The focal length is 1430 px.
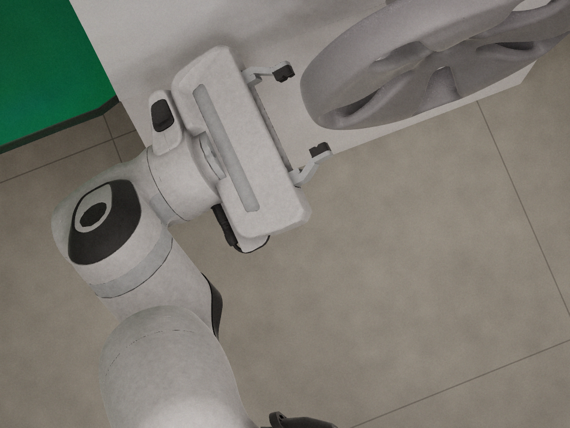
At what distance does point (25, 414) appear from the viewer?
236.2 centimetres

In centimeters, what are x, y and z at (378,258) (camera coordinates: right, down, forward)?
(15.6, 7.4, 239.6)

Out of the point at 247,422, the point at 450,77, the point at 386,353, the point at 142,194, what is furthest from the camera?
the point at 386,353

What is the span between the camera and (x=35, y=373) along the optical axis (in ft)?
7.79

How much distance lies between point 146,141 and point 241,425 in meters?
0.76

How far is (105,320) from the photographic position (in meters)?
2.39

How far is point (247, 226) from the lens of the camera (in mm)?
1442

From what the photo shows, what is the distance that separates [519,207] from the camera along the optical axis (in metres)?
2.41

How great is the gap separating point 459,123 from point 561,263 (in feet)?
0.95

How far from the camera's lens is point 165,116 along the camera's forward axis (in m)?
1.46

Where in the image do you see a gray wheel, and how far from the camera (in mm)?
[467,48], 1418 mm

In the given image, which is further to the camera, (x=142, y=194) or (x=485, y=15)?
(x=142, y=194)

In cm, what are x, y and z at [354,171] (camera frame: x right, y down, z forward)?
(11.7, -7.2, 242.3)

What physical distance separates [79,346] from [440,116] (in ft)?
2.36

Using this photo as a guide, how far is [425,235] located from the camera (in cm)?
240.1

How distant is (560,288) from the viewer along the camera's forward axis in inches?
93.74

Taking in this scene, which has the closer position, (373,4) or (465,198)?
(373,4)

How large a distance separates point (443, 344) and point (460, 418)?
12.4 centimetres
